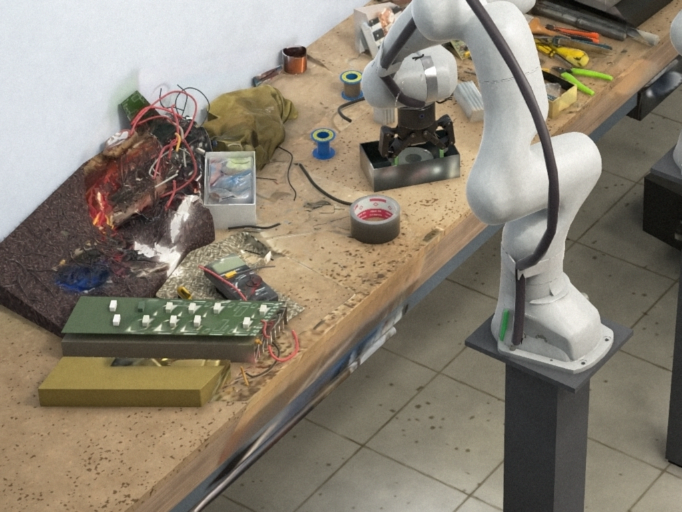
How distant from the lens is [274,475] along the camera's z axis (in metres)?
4.967

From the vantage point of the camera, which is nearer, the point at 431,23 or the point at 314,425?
the point at 431,23

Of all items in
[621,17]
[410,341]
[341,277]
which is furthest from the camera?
[410,341]

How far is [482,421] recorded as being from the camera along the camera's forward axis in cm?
508.8

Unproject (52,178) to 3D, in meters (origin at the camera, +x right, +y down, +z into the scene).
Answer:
(-0.557, -0.150, 4.335)

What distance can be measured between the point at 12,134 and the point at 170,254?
374 mm

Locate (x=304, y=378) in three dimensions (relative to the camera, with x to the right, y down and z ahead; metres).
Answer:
(-0.067, 0.224, 4.107)

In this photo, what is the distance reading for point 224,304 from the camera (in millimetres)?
4098

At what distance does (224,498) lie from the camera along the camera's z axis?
4912mm

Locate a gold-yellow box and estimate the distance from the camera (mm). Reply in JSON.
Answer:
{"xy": [138, 383], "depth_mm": 3952}

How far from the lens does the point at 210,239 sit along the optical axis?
433.8 cm

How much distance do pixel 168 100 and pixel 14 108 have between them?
0.465 meters

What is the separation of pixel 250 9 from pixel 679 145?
0.936 metres

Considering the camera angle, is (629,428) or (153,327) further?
(629,428)

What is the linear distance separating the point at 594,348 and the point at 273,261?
26.08 inches

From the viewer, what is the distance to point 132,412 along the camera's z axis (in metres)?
3.956

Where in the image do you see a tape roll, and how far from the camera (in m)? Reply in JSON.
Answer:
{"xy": [381, 236], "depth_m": 4.315}

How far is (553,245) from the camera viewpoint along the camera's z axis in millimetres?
3927

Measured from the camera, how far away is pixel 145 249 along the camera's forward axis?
4.301 m
